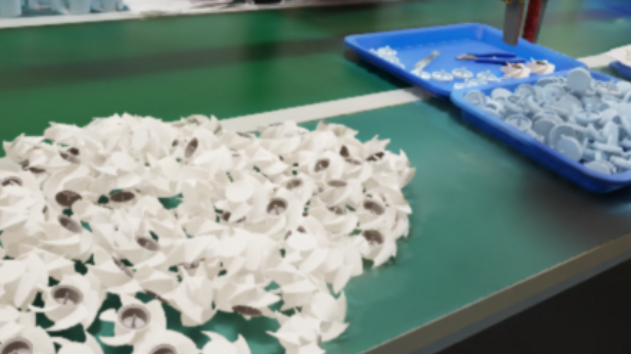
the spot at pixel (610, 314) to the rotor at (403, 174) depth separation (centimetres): 111.5
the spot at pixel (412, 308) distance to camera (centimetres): 54.8
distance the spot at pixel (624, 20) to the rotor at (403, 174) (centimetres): 110.0
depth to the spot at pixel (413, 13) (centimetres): 135.0
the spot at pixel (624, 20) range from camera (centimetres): 152.1
